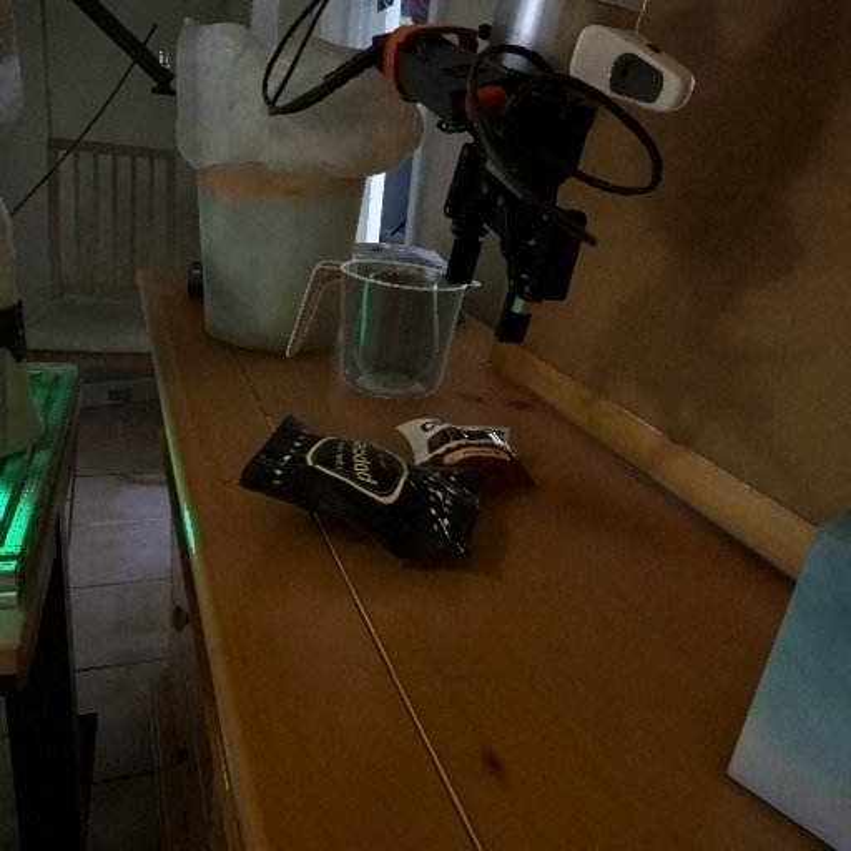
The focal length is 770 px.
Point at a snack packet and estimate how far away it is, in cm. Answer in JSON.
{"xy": [467, 452], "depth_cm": 60.9}
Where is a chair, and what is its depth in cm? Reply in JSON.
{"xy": [113, 336], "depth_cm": 220.4}
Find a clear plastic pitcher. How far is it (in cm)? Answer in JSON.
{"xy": [381, 316], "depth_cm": 73.7}
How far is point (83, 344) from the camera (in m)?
2.185
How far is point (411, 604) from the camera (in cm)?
45.6
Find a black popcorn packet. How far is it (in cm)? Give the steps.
Pixel: (429, 507)
Edge pixels: (251, 459), (475, 524)
Span in the image = √((475 − 251)² + (524 − 459)²) = 233 px
Actual span ≈ 15.5 cm
Depth = focal length × actual span ÷ span in the image = 770 × 15.5 ÷ 233 = 51.2 cm
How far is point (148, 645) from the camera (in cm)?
169.8
